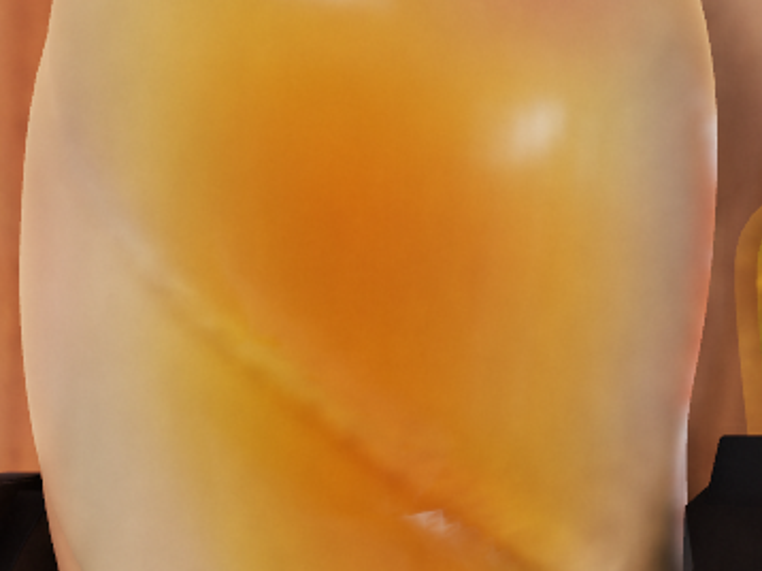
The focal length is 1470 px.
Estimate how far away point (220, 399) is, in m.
0.062
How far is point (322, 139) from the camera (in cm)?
5.7
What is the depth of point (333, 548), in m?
0.065
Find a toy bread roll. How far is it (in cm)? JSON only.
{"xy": [431, 154], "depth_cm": 5.7}
